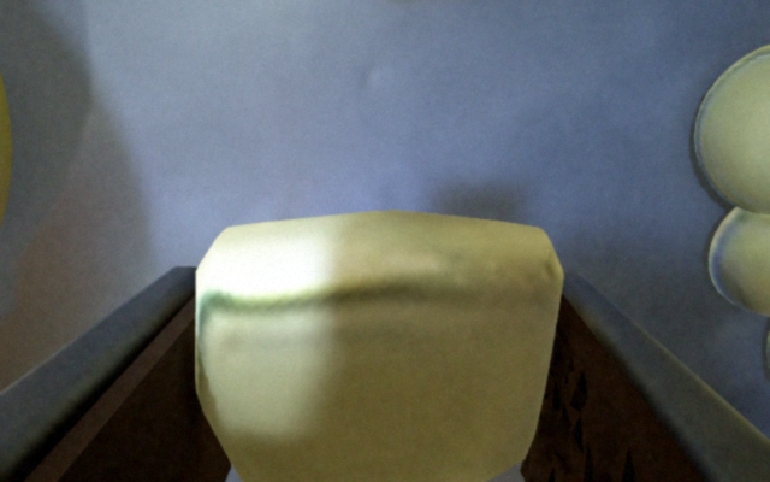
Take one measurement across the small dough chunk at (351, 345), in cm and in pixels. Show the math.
Real size ≈ 3.4 cm
Opposite edges: (194, 345), (553, 345)
Size in pixels = 553 − 194 = 359 px
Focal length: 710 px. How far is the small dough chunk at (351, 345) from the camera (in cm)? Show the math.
Distance from the camera = focal length × real size ÷ size in pixels = 710 × 3.4 ÷ 359 = 6.7 cm
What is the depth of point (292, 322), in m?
0.06
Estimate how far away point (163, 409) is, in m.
0.06
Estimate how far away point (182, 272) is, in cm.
8.2
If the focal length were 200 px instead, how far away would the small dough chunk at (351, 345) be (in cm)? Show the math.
Distance from the camera = focal length × real size ÷ size in pixels = 200 × 3.4 ÷ 359 = 1.9 cm
